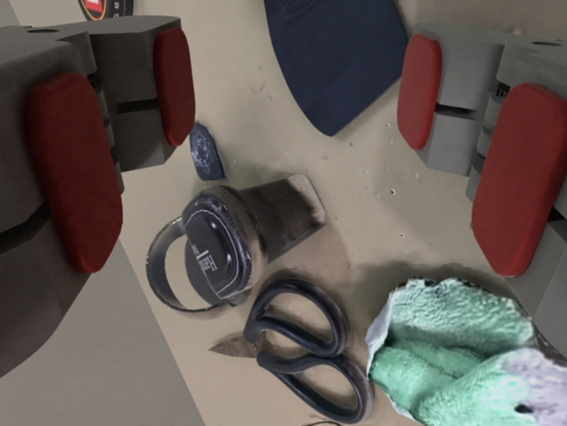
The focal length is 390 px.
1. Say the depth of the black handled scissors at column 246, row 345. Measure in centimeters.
roughly 35.0 centimeters
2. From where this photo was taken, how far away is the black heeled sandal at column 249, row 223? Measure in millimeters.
roughly 187 millimeters
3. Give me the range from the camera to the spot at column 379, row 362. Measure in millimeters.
roughly 197 millimeters
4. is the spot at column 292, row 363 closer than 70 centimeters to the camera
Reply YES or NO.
YES
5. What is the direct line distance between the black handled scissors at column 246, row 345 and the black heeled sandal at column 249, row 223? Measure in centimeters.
roughly 19.9 centimeters
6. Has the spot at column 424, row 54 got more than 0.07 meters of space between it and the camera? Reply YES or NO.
YES
